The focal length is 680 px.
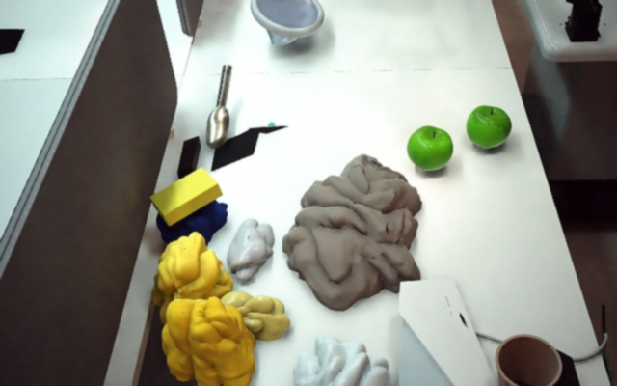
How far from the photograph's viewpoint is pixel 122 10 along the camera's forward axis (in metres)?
1.044

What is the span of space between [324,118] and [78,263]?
63.1cm

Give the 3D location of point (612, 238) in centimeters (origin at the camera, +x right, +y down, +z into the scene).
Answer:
(92.3, 13.9, 206.1)

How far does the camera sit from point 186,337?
0.913 m

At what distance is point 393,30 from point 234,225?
664 millimetres

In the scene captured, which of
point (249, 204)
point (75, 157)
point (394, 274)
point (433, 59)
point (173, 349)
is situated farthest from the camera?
point (433, 59)

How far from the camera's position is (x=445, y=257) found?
1.087m

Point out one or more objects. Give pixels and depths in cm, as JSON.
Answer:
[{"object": "grey crumpled cloth", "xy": [339, 254], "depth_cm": 102.3}, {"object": "yellow rectangular block", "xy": [200, 180], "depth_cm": 110.1}, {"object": "black angular sheet", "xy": [224, 154], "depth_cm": 128.0}]

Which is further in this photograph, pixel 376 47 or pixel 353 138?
pixel 376 47

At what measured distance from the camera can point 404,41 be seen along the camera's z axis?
151.9 cm

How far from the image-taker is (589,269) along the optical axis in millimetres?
1985

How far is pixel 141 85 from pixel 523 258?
0.682m

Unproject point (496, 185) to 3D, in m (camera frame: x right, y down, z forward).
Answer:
(0.329, -0.013, 1.192)

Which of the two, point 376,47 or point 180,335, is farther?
point 376,47

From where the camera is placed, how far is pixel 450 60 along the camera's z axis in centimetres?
146.1

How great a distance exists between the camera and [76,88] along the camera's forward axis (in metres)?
0.881

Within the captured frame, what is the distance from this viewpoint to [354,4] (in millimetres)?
1642

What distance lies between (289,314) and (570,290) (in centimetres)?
42.6
